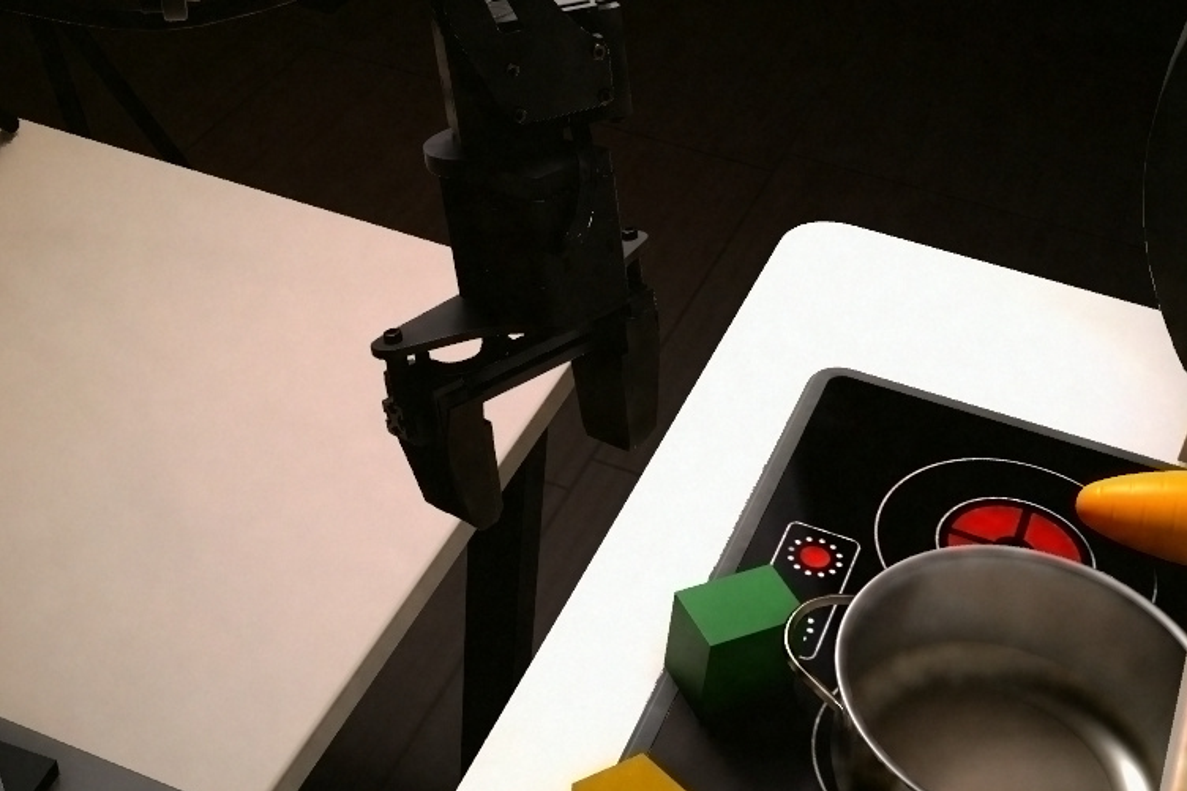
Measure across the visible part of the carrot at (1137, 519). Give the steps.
True span ≈ 2.9 cm
Edge pixels: (1133, 549), (1146, 472)
Apparent span = √((1146 − 1133)² + (549 − 472)²) = 78 px
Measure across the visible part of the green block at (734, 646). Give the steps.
True span ≈ 4.5 cm
Edge pixels: (715, 579), (751, 701)
Apparent span = √((751 − 715)² + (701 − 579)²) = 127 px
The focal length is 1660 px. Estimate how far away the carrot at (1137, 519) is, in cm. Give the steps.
Depth = focal length × true span / apparent span = 1660 × 2.9 / 78 = 61.7 cm
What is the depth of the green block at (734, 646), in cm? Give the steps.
Depth = focal length × true span / apparent span = 1660 × 4.5 / 127 = 58.8 cm
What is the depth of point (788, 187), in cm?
187.2
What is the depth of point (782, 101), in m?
2.017
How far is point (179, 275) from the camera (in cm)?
94.9
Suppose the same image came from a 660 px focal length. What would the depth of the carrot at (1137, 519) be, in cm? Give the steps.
Depth = focal length × true span / apparent span = 660 × 2.9 / 78 = 24.5 cm
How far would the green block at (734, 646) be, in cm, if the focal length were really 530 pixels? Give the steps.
Depth = focal length × true span / apparent span = 530 × 4.5 / 127 = 18.8 cm
